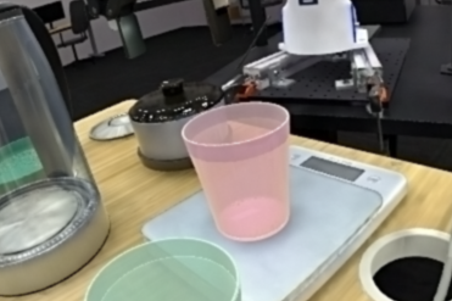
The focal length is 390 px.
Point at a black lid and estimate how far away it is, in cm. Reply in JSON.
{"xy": [168, 106], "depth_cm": 44.6}
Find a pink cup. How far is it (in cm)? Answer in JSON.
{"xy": [223, 154], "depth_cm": 24.2}
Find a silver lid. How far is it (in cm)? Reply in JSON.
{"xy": [109, 131], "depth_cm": 62.5}
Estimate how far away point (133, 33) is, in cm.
33.7
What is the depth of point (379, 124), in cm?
54.9
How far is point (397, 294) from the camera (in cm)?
110.8
